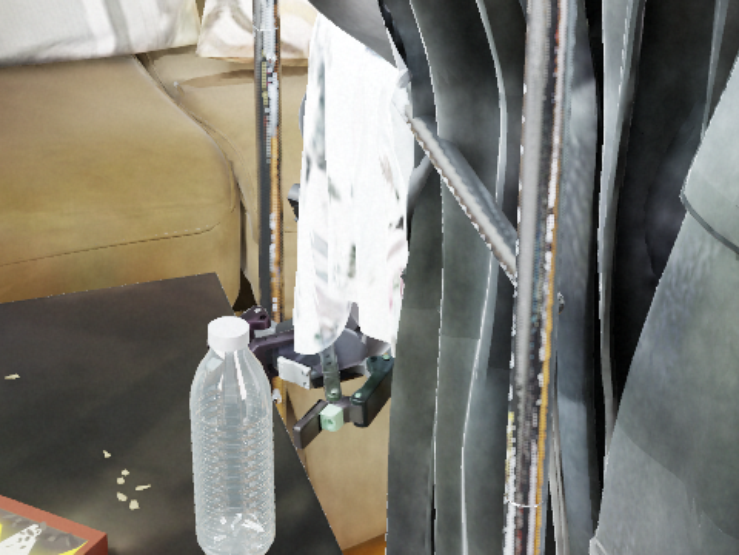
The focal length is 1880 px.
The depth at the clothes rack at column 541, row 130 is 0.9 metres.
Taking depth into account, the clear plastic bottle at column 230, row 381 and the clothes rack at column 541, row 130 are 0.5 metres apart.
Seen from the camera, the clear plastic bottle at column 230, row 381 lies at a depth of 1.4 metres.
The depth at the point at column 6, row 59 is 2.2 metres.
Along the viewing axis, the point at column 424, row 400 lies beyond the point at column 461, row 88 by 0.2 metres.
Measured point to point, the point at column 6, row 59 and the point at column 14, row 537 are 0.9 metres apart.
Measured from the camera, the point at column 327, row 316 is 1.4 metres away.
